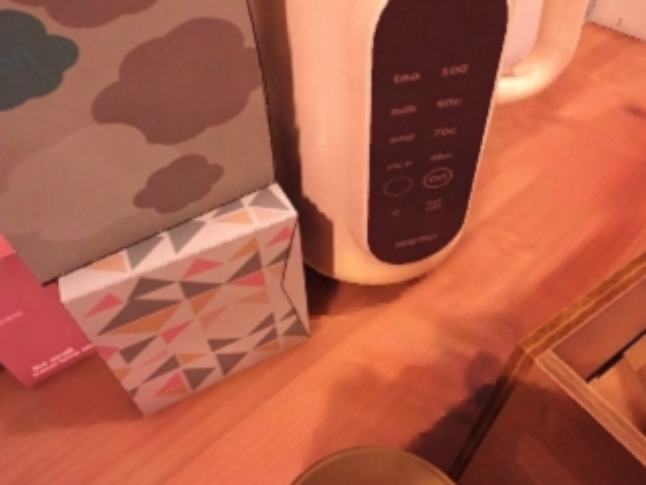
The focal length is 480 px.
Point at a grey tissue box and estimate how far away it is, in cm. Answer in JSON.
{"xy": [120, 132], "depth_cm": 19.0}
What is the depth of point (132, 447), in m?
0.277
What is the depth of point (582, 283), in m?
0.363
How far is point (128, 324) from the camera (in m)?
0.231
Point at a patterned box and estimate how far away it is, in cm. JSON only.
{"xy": [210, 322], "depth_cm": 26.2}
